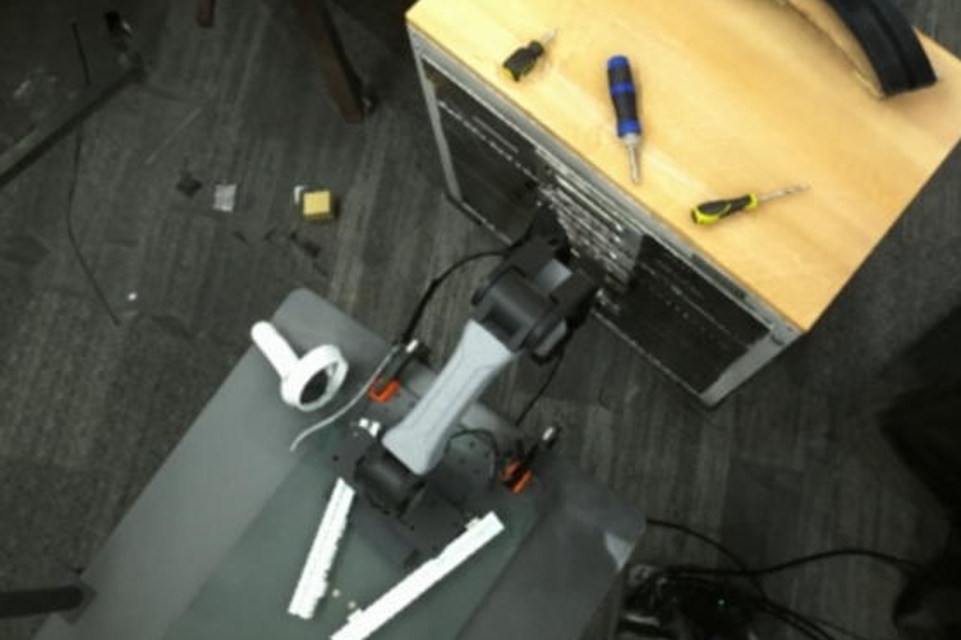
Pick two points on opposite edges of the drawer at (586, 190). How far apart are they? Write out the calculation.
Real span ≈ 64.2 cm
Edges: (421, 60), (767, 333)
Span in pixels = sqrt((767 - 421)^2 + (333 - 60)^2) = 441 px
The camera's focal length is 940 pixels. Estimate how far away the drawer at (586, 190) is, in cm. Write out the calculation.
Distance = focal length * real span / span in pixels = 940 * 64.2 / 441 = 136.8 cm
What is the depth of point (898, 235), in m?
2.186
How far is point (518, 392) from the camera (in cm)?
208.7
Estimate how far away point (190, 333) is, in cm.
210.9
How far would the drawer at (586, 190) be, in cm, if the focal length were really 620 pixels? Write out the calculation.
Distance = focal length * real span / span in pixels = 620 * 64.2 / 441 = 90.3 cm
